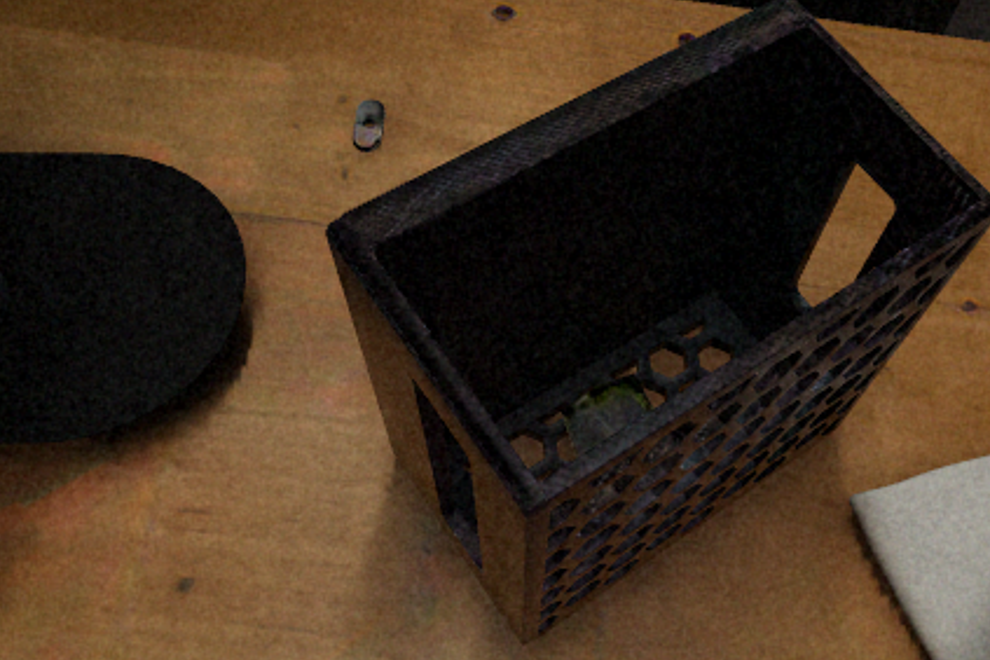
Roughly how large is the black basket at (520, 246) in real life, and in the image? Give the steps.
Real size ≈ 16.3 cm
Edge pixels: (395, 457), (901, 105)
Size in pixels = √((901 - 395)² + (457 - 105)²) = 616 px
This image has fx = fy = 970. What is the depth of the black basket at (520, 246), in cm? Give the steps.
Distance from the camera = focal length · real size / size in pixels = 970 · 16.3 / 616 = 25.7 cm
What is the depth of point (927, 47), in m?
0.43
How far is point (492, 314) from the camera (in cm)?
26.4
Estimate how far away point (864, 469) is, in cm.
34.0
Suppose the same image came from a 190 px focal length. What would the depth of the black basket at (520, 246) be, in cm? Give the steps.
Distance from the camera = focal length · real size / size in pixels = 190 · 16.3 / 616 = 5.0 cm
